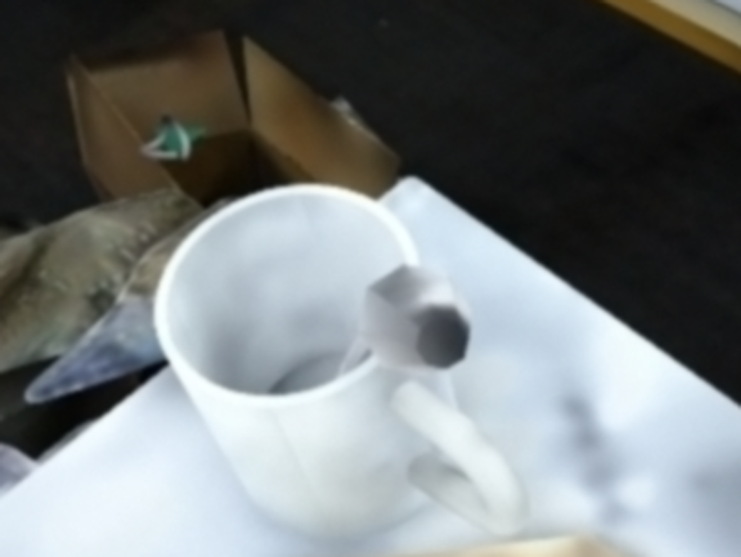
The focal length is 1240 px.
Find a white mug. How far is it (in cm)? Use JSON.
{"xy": [319, 441], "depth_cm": 30.7}
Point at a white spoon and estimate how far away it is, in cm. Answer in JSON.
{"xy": [431, 314], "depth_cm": 22.8}
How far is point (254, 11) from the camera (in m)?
2.147
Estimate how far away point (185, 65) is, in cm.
155.4
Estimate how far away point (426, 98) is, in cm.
195.7
